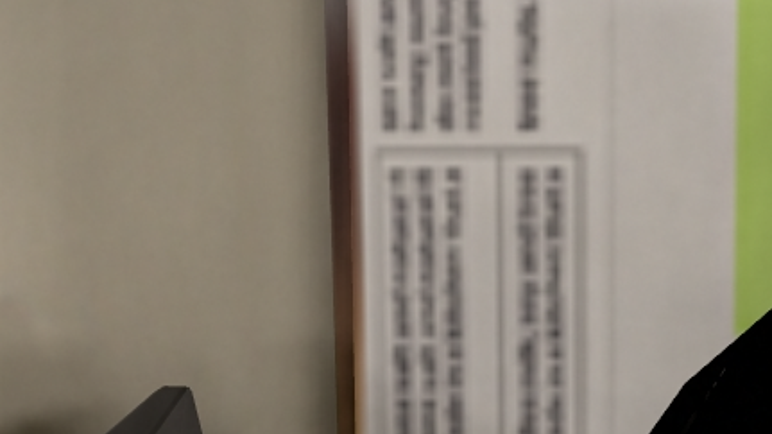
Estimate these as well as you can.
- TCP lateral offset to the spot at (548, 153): 0.4in left
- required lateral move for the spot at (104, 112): left
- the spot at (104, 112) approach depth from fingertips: 1.5in
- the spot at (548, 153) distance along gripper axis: 1.0in
